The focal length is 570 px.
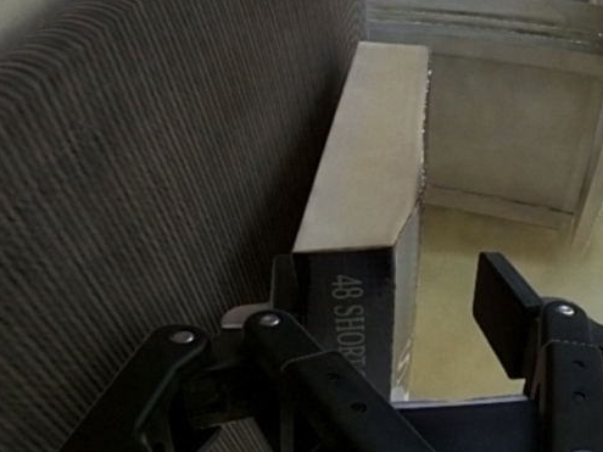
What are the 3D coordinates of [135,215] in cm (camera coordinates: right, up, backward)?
(-3.6, 0.3, -11.9)

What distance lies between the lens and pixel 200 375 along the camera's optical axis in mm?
110

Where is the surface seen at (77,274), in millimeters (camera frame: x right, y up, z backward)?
(-44, -9, -105)

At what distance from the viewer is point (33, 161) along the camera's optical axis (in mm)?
93

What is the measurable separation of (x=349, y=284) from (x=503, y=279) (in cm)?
4.4

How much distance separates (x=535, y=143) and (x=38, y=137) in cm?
45.1

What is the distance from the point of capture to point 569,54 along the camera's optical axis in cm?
34.2

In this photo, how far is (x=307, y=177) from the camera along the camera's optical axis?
200 millimetres

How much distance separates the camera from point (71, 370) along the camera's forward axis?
0.347ft

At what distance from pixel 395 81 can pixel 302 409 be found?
4.84 inches

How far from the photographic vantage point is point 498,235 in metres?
0.682

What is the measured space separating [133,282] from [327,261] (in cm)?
4.4

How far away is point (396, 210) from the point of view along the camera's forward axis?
136mm

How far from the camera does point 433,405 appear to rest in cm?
9.6

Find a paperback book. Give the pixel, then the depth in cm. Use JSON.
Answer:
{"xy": [379, 138], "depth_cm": 15.8}
